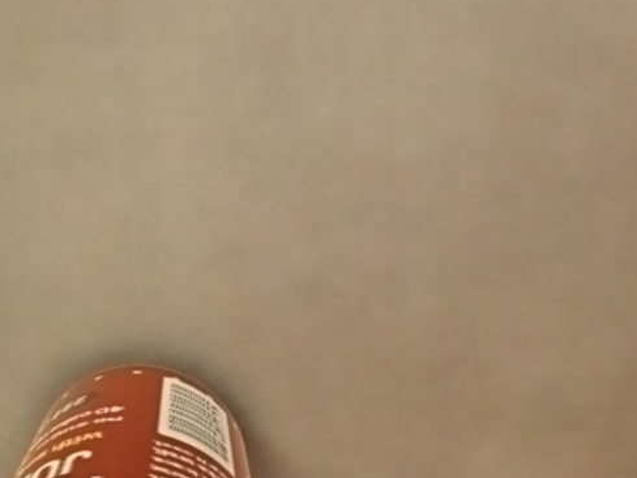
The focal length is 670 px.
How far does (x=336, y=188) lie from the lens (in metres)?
0.175

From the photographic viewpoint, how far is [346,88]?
6.78 inches

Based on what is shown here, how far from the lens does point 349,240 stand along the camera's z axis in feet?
0.583

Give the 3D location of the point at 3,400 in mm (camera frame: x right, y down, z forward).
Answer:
(-86, 44, 165)

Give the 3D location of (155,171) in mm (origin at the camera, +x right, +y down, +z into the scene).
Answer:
(-41, -17, 166)

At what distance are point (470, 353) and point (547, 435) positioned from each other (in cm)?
4.2

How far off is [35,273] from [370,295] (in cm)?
8.9

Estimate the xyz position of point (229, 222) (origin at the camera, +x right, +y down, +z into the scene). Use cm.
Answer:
(-2.3, -0.4, 17.1)

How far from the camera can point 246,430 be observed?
17.9 cm

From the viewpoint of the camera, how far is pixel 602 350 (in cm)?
19.8

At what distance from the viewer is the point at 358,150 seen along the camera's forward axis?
0.175 m

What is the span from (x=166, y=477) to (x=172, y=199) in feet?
0.260

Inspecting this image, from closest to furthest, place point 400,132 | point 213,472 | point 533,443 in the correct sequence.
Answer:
point 213,472
point 400,132
point 533,443

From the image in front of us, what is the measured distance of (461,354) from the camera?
188 millimetres

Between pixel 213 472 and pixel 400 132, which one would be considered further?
pixel 400 132

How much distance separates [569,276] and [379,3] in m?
0.095

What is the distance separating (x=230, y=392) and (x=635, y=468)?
145 mm

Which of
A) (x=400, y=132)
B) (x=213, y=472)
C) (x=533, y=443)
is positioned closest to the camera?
(x=213, y=472)

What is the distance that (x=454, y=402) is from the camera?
0.190 m

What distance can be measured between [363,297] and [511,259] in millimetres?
45

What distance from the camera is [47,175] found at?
0.526ft

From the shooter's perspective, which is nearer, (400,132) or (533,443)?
(400,132)
